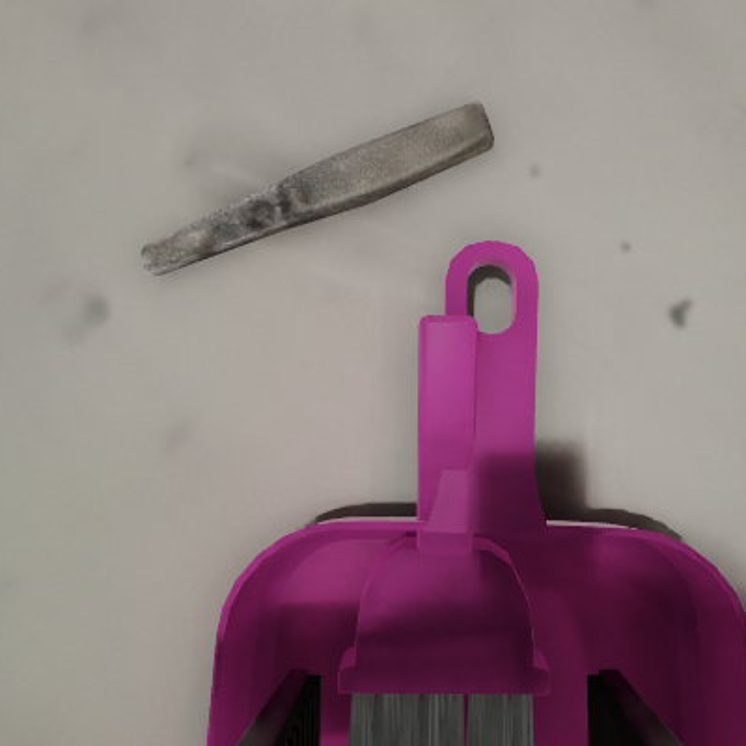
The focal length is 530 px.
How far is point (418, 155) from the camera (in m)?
0.15
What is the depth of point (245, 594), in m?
0.13
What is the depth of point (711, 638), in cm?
13.5
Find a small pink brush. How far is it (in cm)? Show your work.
Location: (424, 627)
Opposite edges: (356, 637), (533, 637)
Size in pixels = 533 − 356 = 177 px
Real size ≈ 4.3 cm
Depth = focal length × real size / size in pixels = 530 × 4.3 / 177 = 12.9 cm
